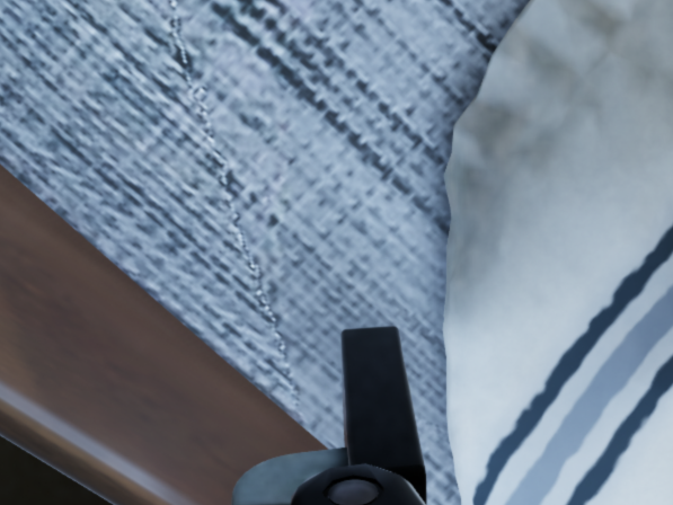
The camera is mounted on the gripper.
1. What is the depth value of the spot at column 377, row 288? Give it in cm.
About 18.7 cm.
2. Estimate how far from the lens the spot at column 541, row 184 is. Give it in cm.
About 17.7 cm.
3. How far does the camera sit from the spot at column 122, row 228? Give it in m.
About 0.181 m.
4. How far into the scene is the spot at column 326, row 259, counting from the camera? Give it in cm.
About 18.5 cm.
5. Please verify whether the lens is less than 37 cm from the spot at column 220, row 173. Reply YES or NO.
YES.
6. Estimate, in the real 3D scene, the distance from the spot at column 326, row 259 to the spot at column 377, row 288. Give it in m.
About 0.008 m.
